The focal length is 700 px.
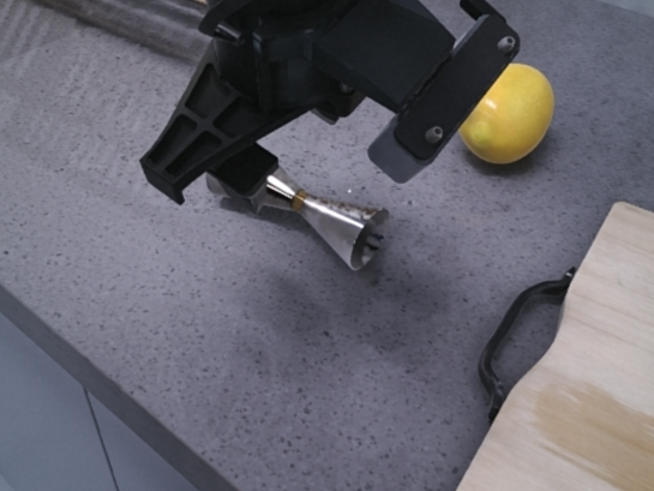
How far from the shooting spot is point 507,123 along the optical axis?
47.8 cm

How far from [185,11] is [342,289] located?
0.395m

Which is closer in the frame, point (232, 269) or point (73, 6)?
point (232, 269)

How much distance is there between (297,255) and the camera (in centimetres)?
44.1

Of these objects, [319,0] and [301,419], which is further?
[301,419]

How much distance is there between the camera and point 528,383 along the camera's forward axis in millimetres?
354

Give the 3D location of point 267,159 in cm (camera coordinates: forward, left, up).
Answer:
(31.6, 2.7, 3.9)

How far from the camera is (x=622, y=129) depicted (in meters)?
0.562

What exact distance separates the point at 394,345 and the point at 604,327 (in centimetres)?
11.2

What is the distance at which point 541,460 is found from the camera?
1.060 ft

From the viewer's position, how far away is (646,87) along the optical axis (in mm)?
611

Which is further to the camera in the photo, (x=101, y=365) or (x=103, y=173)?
(x=103, y=173)

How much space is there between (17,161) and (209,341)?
0.224 metres

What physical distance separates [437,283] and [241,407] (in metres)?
0.144

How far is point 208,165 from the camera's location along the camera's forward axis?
0.959ft

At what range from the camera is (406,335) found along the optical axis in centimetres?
39.7

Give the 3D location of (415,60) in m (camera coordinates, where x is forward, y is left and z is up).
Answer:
(0.261, -0.033, 0.068)

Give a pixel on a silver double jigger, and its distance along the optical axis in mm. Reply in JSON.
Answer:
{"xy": [343, 228], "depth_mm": 411}
